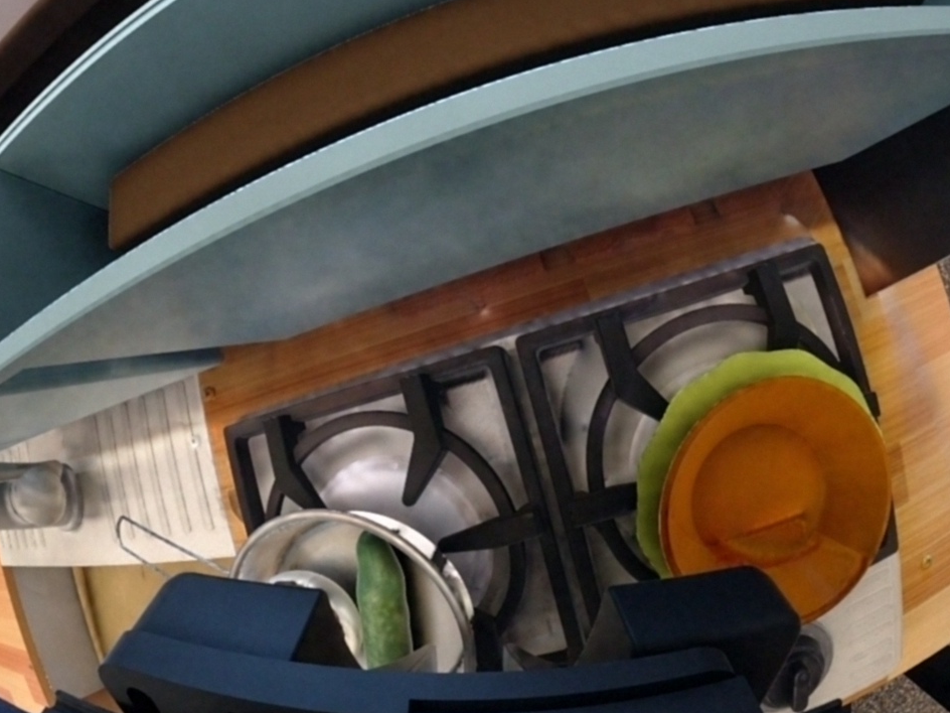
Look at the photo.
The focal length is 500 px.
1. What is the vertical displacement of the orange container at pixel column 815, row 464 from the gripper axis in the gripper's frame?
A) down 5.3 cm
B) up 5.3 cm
B
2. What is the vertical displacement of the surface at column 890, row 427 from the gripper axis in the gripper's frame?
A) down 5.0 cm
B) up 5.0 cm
B
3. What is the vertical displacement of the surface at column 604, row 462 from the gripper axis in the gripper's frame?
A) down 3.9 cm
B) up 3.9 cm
B
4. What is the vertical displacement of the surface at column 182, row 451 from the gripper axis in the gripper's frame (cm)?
Up 1.0 cm.
